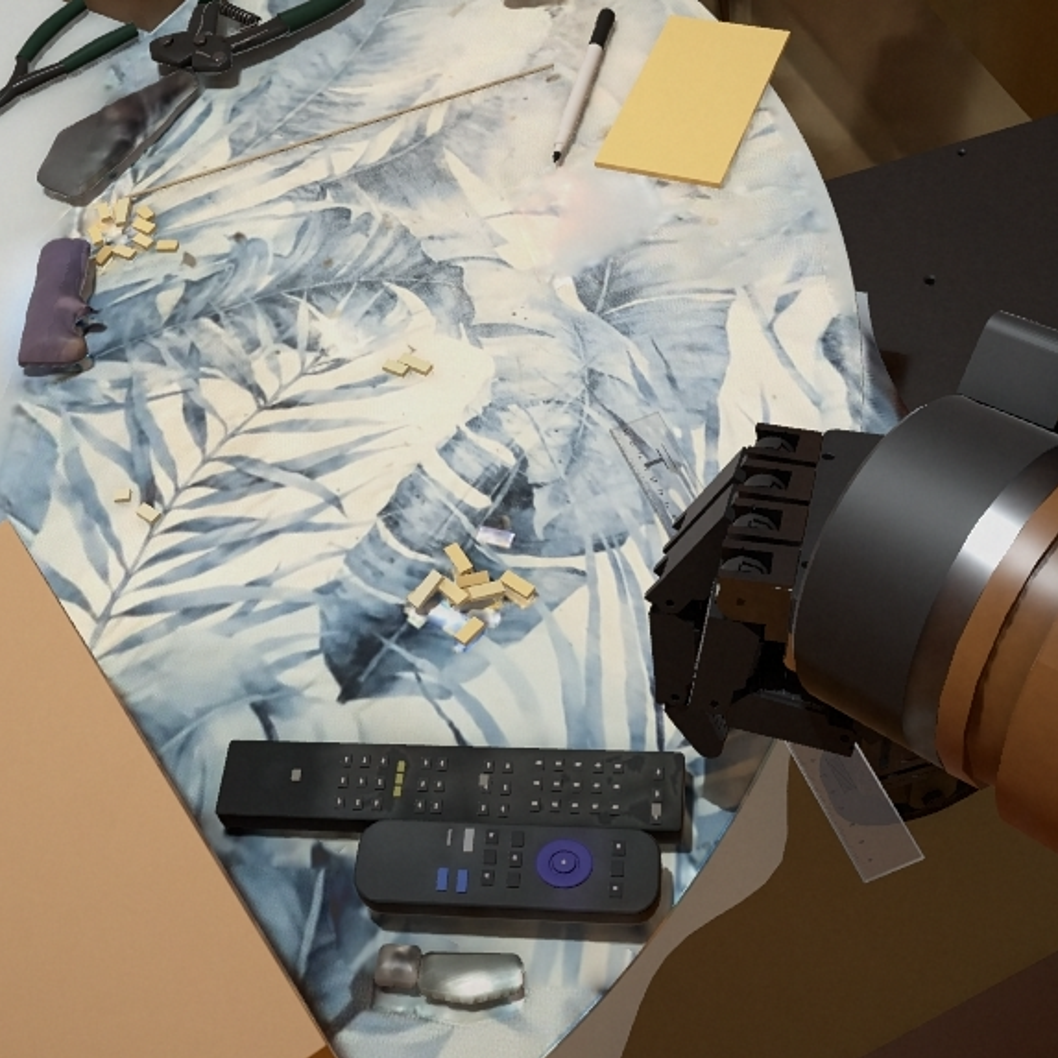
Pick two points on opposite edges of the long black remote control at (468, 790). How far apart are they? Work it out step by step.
Real size ≈ 22.3 cm
Endpoints: (221, 781), (684, 798)
Size in the image = √((684 - 221)² + (798 - 781)²) = 463 px
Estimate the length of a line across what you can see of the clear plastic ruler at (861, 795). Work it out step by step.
Real size ≈ 3.0 cm
Endpoints: (826, 815), (881, 784)
Size in the image = √((881 - 826)² + (815 - 784)²) = 63 px
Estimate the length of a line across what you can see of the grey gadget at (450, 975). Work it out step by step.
Real size ≈ 6.7 cm
Endpoints: (375, 969), (522, 981)
Size in the image = √((522 - 375)² + (981 - 969)²) = 147 px
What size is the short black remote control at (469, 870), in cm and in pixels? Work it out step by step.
Real size ≈ 13.9 cm
Endpoints: (354, 866), (660, 877)
Size in the image = √((660 - 354)² + (877 - 866)²) = 306 px
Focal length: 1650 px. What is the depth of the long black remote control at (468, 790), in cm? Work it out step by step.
Depth = focal length · real size / size in the image = 1650 · 22.3 / 463 = 79.5 cm
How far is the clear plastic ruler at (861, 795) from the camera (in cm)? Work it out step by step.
Depth = focal length · real size / size in the image = 1650 · 3.0 / 63 = 78.6 cm
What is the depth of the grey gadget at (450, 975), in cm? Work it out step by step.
Depth = focal length · real size / size in the image = 1650 · 6.7 / 147 = 75.2 cm
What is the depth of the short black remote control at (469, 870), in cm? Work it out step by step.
Depth = focal length · real size / size in the image = 1650 · 13.9 / 306 = 75.0 cm
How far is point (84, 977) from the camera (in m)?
0.637
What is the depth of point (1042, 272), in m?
1.419
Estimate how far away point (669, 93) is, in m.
1.057
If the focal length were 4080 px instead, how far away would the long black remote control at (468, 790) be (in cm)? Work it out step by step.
Depth = focal length · real size / size in the image = 4080 · 22.3 / 463 = 196.5 cm
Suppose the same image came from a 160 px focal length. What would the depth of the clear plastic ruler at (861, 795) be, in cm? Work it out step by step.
Depth = focal length · real size / size in the image = 160 · 3.0 / 63 = 7.6 cm
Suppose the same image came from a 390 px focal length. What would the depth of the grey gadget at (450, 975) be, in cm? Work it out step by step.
Depth = focal length · real size / size in the image = 390 · 6.7 / 147 = 17.8 cm
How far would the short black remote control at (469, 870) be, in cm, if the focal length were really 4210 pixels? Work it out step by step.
Depth = focal length · real size / size in the image = 4210 · 13.9 / 306 = 191.2 cm
